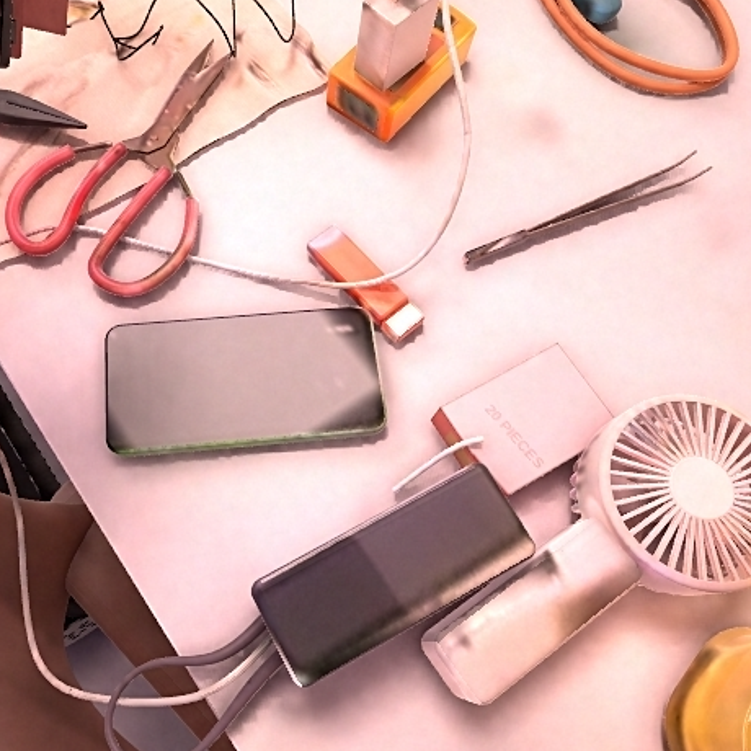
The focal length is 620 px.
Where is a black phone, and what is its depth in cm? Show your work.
Position in the image: (224, 369)
Opposite edges: (106, 392), (380, 370)
Apparent size = sqrt((380 - 106)^2 + (392 - 370)^2) = 275 px
True size ≈ 15.9 cm
Distance from the camera = focal length * true size / apparent size = 620 * 15.9 / 275 = 35.8 cm
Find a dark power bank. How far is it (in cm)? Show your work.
Position in the image: (413, 551)
Opposite edges: (276, 569), (337, 670)
Apparent size = sqrt((337 - 276)^2 + (670 - 569)^2) = 118 px
True size ≈ 5.1 cm
Distance from the camera = focal length * true size / apparent size = 620 * 5.1 / 118 = 26.8 cm
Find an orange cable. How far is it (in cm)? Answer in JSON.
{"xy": [580, 28], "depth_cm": 45.0}
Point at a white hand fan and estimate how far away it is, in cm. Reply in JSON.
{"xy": [668, 492], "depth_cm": 30.7}
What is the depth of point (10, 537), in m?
0.528
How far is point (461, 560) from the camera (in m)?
0.289
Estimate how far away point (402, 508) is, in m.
0.295
